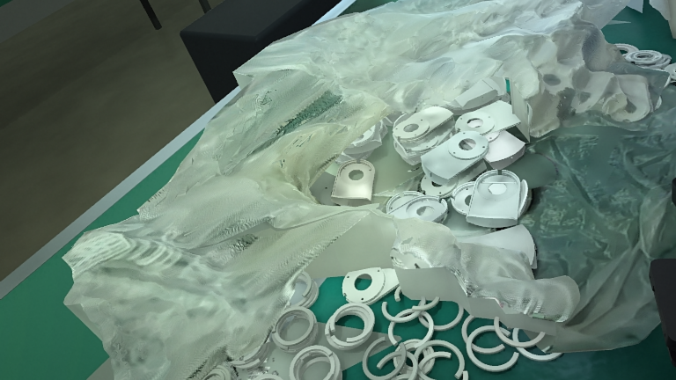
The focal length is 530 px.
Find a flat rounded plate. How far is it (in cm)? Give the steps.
Pixel: (444, 158)
Edge pixels: (426, 175), (485, 137)
Apparent size = √((485 − 426)² + (175 − 137)²) = 70 px
Real size ≈ 9.1 cm
Distance from the camera = focal length × real size / apparent size = 530 × 9.1 / 70 = 68.9 cm
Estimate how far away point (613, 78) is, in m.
0.685
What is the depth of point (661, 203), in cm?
54.8
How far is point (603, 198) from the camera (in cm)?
59.1
